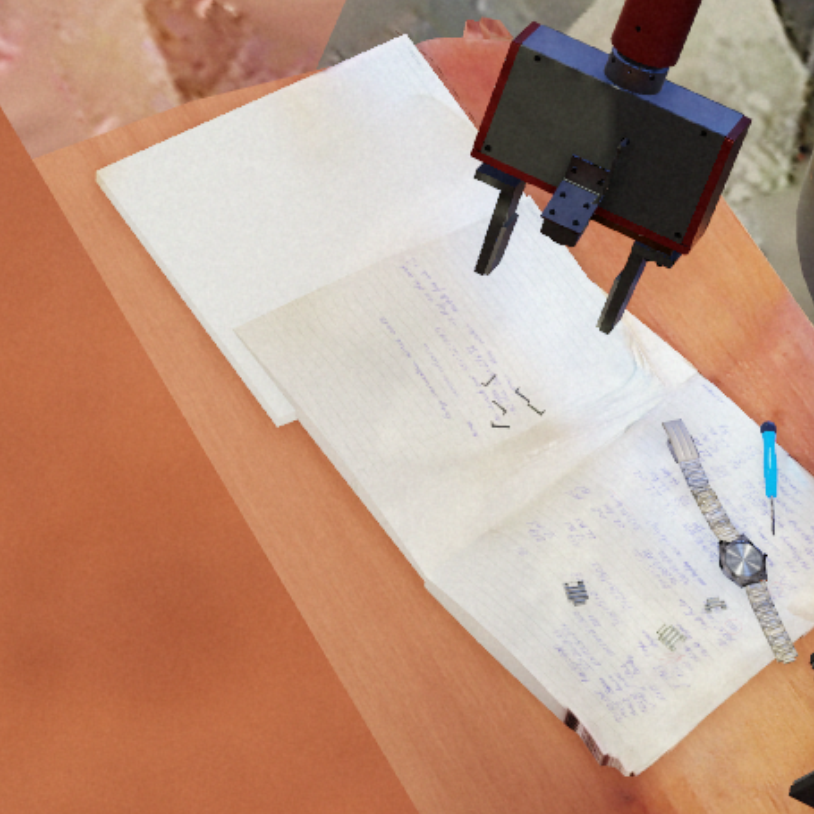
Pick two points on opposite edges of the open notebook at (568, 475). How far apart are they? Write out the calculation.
Actual size ~ 37.6 cm
Edges: (363, 268), (761, 670)
Size in the image = sqrt((761 - 363)**2 + (670 - 268)**2) = 566 px
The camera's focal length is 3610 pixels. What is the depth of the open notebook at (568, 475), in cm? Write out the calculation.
Depth = focal length * actual size / size in the image = 3610 * 37.6 / 566 = 239.8 cm
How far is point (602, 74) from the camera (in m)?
2.20
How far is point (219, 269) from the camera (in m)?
2.40
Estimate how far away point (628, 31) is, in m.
2.18
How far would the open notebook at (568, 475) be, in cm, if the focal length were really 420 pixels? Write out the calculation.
Depth = focal length * actual size / size in the image = 420 * 37.6 / 566 = 27.9 cm
